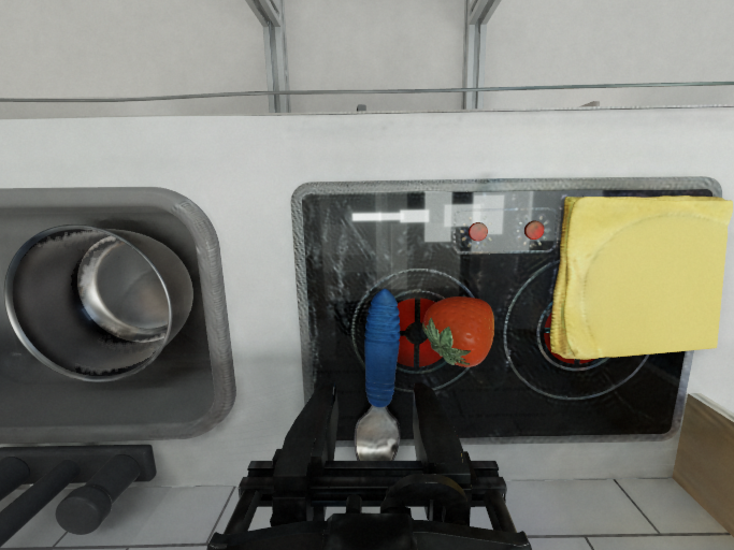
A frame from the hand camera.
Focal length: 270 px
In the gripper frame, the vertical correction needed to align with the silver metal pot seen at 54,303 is 1 inch up.
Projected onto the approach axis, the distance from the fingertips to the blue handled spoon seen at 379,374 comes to 1 inch.
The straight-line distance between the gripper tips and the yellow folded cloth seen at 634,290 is 7 inches.
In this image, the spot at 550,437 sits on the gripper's right.
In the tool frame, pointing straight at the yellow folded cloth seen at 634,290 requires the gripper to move up.
